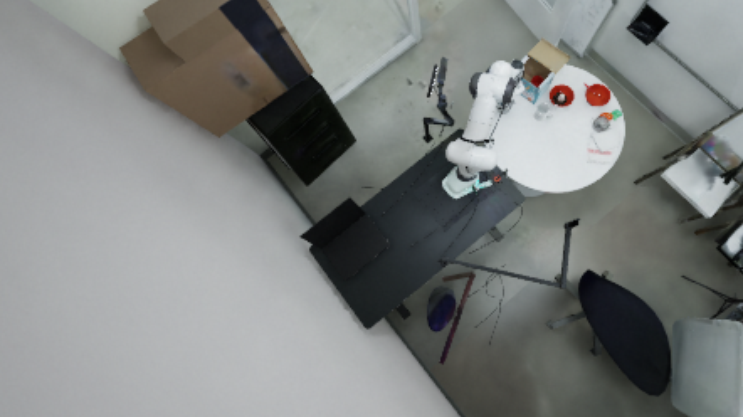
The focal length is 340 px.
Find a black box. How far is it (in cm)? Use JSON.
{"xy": [306, 145], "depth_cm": 252.5}
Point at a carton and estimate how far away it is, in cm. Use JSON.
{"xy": [216, 79], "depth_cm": 180.9}
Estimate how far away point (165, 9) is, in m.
1.545
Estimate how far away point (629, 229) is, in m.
2.775
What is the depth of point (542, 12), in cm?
290.5
